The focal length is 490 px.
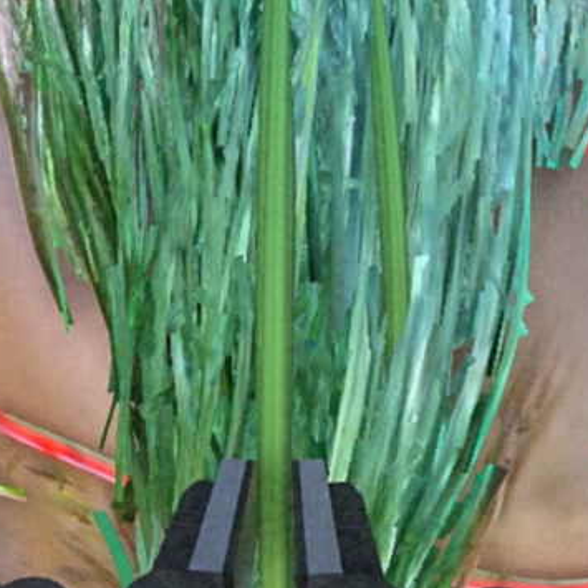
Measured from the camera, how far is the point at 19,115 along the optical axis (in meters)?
0.17

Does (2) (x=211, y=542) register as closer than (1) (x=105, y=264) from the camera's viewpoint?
Yes

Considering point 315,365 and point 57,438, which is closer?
point 315,365

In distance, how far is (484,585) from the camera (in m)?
0.18

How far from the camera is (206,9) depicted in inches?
6.11

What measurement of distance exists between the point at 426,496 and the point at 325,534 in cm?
6.6

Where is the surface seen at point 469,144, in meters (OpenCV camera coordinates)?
(0.056, -0.047, 0.144)

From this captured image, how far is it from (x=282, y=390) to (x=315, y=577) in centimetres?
4.5

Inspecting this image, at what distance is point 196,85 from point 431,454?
0.463 ft

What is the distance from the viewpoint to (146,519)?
0.495 feet

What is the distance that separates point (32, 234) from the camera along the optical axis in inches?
6.87

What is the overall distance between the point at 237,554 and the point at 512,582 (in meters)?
0.17

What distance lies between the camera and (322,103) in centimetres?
15.1

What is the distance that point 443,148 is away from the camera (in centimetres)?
14.3

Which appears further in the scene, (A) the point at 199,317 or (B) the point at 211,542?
(A) the point at 199,317

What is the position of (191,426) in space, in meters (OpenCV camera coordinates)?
(-0.031, 0.041, 0.144)

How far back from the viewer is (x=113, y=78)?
6.54 inches

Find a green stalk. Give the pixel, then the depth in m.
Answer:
(275, 19), 0.114 m
